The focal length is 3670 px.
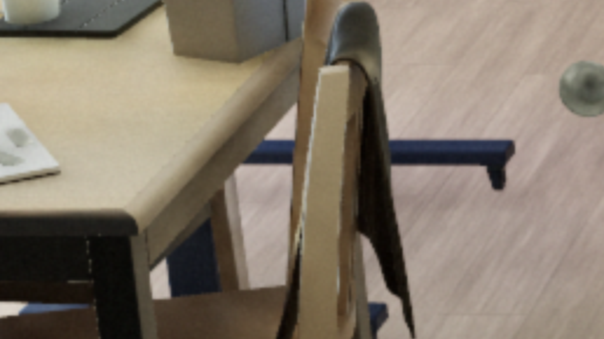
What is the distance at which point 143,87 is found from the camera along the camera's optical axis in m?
4.567

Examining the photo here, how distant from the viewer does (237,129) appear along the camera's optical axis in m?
4.499

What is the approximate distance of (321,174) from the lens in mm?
4216

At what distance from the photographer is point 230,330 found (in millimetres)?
4585

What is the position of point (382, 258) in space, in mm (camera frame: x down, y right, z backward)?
(107, 97, -4405)

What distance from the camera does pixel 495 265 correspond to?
6.107 m

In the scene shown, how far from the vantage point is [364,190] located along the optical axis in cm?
444.3

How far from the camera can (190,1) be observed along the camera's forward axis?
463.0 cm

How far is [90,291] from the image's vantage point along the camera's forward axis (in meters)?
4.951

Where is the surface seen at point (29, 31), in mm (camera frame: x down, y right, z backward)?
(-182, -359, -4830)

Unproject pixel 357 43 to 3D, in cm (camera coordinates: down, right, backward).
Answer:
(-14.7, 6.4, -425.7)

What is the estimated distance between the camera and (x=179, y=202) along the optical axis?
4288 mm
